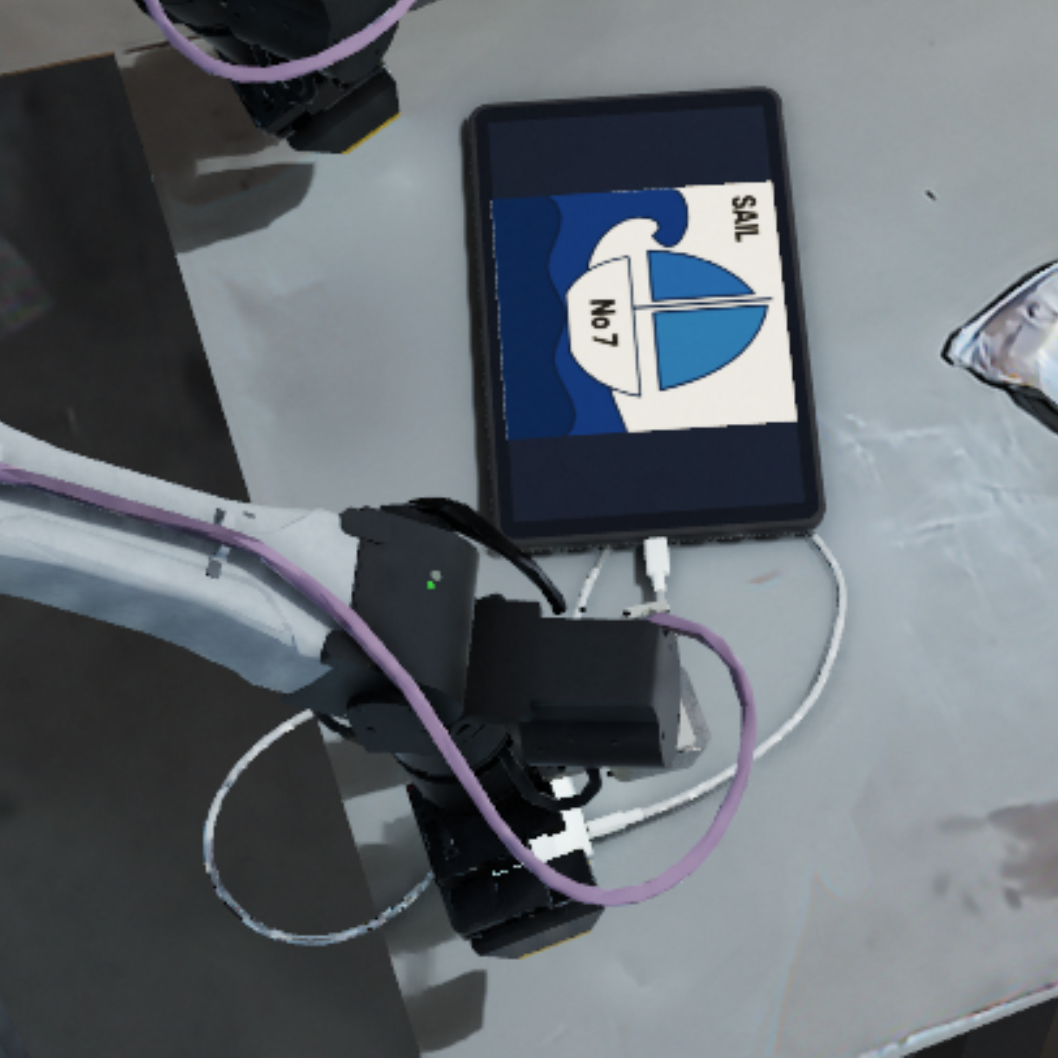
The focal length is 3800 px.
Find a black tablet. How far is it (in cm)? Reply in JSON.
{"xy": [590, 413], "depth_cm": 188.1}
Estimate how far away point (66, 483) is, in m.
1.41
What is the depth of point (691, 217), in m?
1.94
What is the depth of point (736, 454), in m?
1.87
